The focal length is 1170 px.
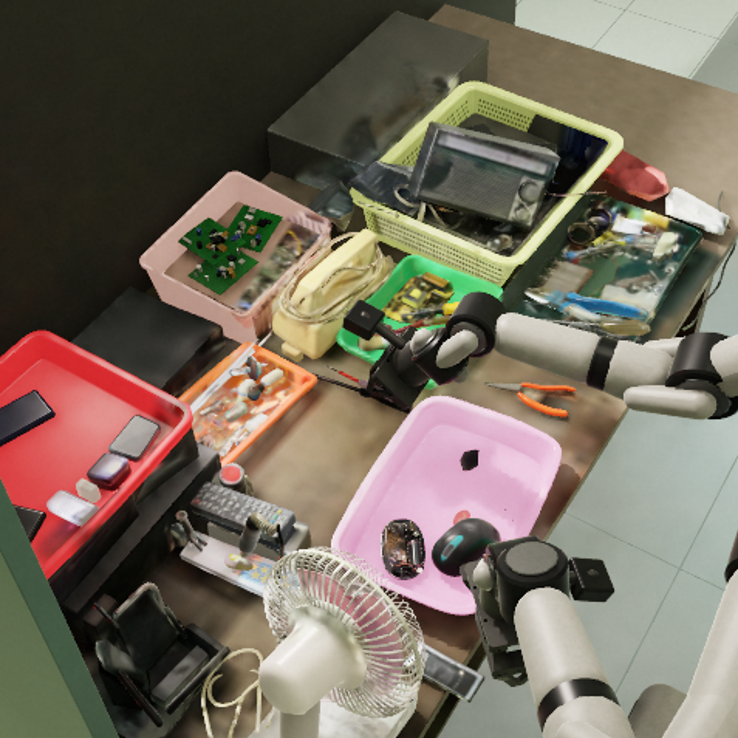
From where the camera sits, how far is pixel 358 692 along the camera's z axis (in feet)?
3.988

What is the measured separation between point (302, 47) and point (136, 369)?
65.5cm

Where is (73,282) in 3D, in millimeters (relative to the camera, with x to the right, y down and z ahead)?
(-421, -124, 1682)

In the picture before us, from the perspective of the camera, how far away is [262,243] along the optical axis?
1802mm

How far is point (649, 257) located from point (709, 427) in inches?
31.07

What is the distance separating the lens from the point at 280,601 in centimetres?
122.9

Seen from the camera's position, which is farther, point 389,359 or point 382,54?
point 382,54

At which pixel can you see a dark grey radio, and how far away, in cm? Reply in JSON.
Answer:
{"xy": [449, 157], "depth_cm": 174.9}

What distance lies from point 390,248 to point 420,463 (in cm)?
44.0

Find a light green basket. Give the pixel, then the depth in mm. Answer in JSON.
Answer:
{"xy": [506, 105], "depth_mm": 2008}

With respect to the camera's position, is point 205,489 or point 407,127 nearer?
point 205,489

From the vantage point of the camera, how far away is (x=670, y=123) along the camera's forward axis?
2.088 metres

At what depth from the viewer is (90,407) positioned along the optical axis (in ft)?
4.793

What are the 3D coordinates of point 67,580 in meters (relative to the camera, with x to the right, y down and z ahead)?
(-0.353, 0.249, 1.377)

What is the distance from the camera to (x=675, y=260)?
183.6 centimetres

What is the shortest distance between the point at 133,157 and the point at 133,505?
53.6cm

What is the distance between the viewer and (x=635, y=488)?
2.409 meters

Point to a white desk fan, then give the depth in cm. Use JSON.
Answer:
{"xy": [348, 650], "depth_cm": 117.6}

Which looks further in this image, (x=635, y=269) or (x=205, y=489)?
(x=635, y=269)

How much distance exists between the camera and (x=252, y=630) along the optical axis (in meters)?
1.435
